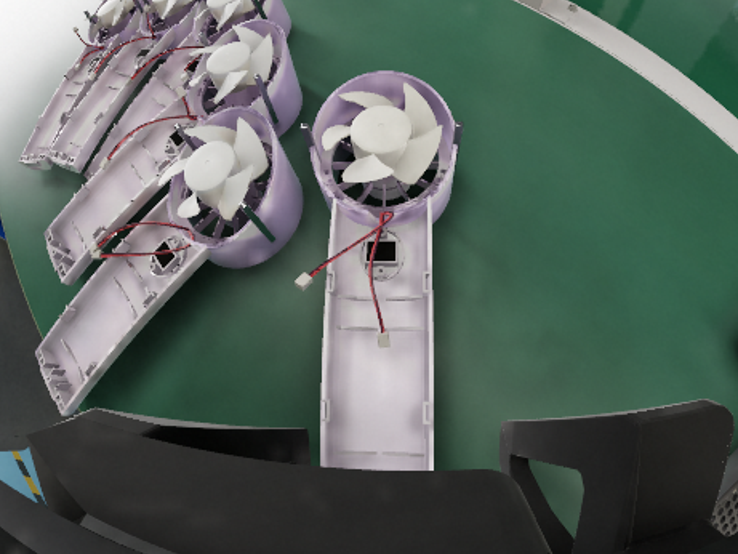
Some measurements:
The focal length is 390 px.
From the lens, point [213, 180] is about 15 centimeters away.
From the lens, point [578, 96] is about 20 centimeters away.
For point [170, 141] versus point [538, 362], the deeper object is point [170, 141].
Along the camera's viewing axis, the fan @ [213, 176] is 15 centimeters out.
The image puts point [631, 96] at a depth of 19 centimeters.
